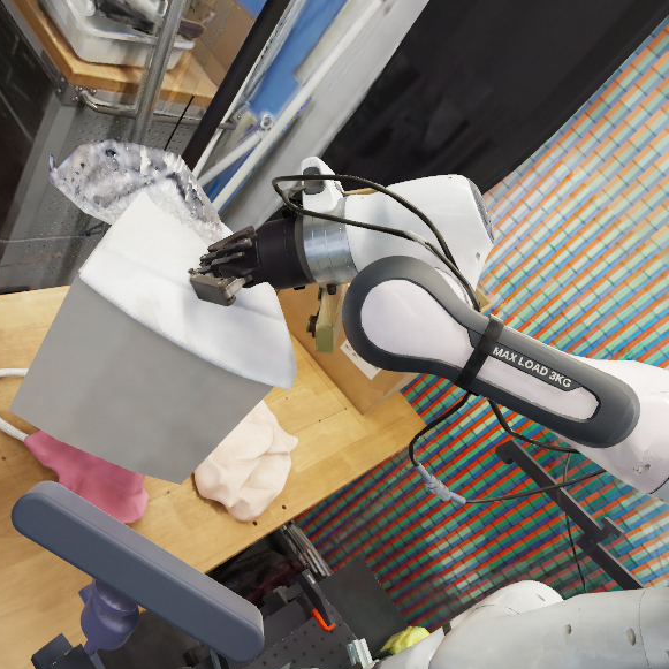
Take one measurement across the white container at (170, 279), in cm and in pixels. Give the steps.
Real size ≈ 40.1 cm
Edges: (139, 473), (188, 169)
Size in pixels = √((188 − 139)² + (473 − 169)²) = 308 px
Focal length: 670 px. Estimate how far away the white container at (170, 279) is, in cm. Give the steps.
Distance = focal length × real size ÷ size in pixels = 670 × 40.1 ÷ 308 = 87.2 cm
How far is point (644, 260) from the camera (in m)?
1.520
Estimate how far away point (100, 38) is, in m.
1.654
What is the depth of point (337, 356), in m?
1.521
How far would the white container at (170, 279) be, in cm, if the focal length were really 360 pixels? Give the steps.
Distance = focal length × real size ÷ size in pixels = 360 × 40.1 ÷ 308 = 46.9 cm
